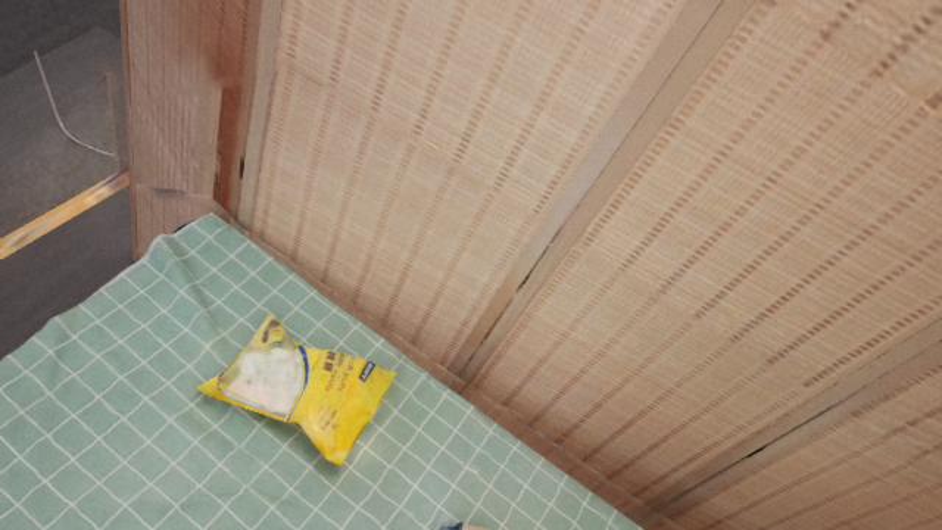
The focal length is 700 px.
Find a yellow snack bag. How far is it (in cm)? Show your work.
Position in the image: (281, 377)
Edge pixels: (241, 351), (370, 420)
Span in the image = √((370 - 241)² + (420 - 351)²) = 146 px
True span ≈ 21.6 cm
Distance from the camera = focal length · true span / span in the image = 700 · 21.6 / 146 = 103.6 cm
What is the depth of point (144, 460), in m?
0.947
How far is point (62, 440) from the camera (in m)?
0.929
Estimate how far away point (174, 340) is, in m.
1.055
